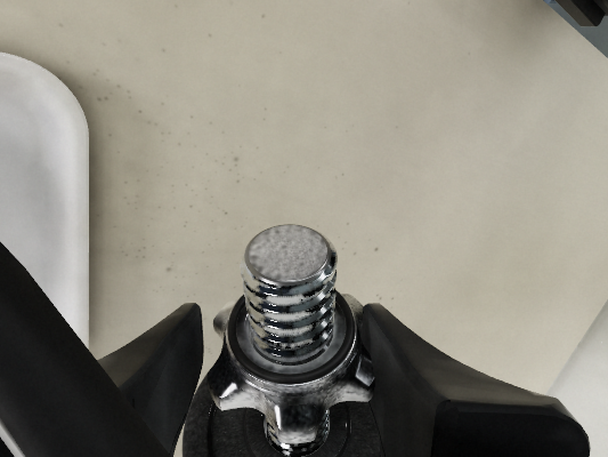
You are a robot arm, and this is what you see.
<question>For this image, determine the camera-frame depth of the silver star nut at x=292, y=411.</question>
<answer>Close to 10.6 cm.</answer>
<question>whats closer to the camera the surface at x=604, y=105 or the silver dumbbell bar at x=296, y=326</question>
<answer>That's the silver dumbbell bar at x=296, y=326.</answer>
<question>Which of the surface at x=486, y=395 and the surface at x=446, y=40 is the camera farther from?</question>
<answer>The surface at x=446, y=40 is the more distant one.</answer>
